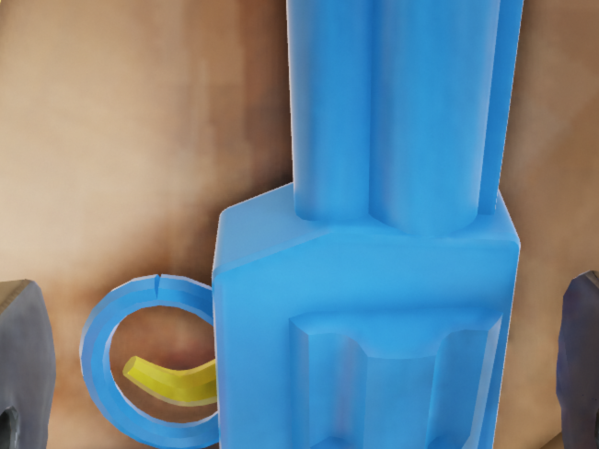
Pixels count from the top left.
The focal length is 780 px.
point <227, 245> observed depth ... 9.6 cm.
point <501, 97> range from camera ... 8.5 cm.
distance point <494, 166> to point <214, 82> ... 3.8 cm.
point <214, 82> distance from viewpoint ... 10.3 cm.
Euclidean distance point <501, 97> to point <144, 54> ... 4.5 cm.
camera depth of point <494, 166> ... 9.0 cm.
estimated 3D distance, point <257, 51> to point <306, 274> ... 3.0 cm.
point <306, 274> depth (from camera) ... 9.2 cm.
